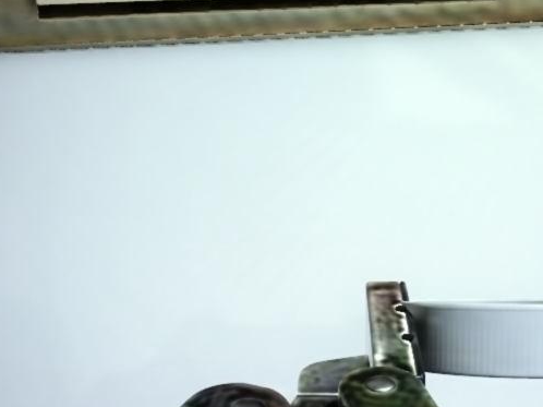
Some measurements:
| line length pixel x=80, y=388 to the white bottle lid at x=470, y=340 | 108 mm. |
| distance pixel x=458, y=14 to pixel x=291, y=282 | 153 mm. |
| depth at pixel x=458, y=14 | 344 mm. |
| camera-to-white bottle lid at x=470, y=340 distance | 139 mm. |
